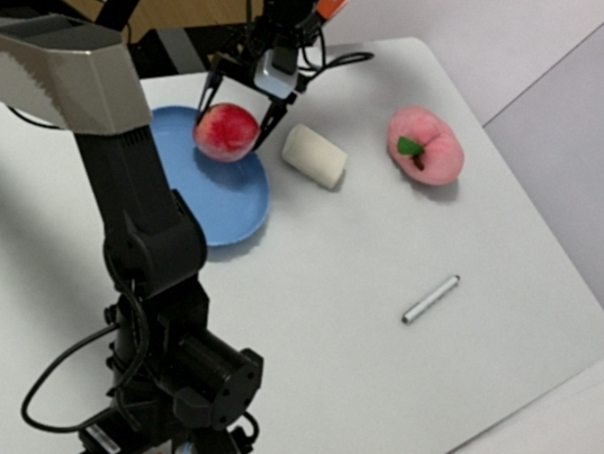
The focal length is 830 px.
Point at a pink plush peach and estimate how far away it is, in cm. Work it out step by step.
Location: (415, 135)
Edges: (393, 114), (456, 177)
Size in the image = √((456 − 393)² + (177 − 114)²) = 89 px
Physical size ≈ 12.8 cm
Depth = focal length × physical size ÷ size in the image = 830 × 12.8 ÷ 89 = 119.4 cm
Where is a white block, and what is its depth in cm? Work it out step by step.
Location: (310, 153)
Edges: (286, 137), (341, 174)
Size in the image = √((341 − 286)² + (174 − 137)²) = 66 px
Physical size ≈ 9.1 cm
Depth = focal length × physical size ÷ size in the image = 830 × 9.1 ÷ 66 = 114.4 cm
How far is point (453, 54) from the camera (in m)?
1.431
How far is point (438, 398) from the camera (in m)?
1.031
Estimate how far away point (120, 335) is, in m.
0.663
